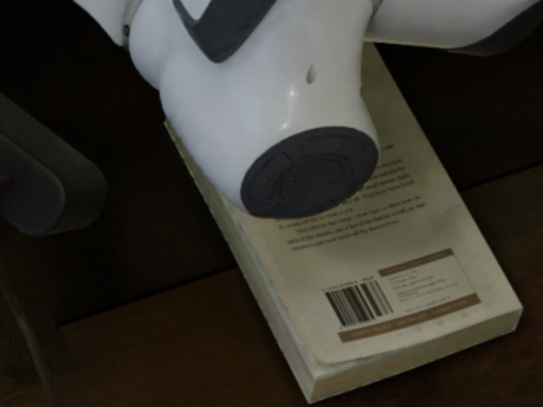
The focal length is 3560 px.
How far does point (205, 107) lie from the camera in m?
1.70

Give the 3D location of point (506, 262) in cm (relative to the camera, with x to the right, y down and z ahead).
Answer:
(13.1, 3.3, 198.4)

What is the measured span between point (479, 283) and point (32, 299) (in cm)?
24.3

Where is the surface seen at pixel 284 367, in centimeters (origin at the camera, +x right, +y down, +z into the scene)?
(0.7, 8.9, 193.7)

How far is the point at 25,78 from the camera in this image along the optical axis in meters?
2.02

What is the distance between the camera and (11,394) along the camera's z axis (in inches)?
75.12

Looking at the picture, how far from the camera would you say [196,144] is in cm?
170.7

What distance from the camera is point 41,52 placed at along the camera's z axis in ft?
6.67

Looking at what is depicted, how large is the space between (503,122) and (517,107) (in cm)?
1.4

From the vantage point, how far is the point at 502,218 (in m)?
2.00

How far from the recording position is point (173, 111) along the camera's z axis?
1.73 metres

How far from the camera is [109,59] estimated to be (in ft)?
6.67

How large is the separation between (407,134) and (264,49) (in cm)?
33.7

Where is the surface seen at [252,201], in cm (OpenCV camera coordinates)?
(-0.9, -0.1, 169.2)

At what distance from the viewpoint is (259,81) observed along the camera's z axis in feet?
5.49
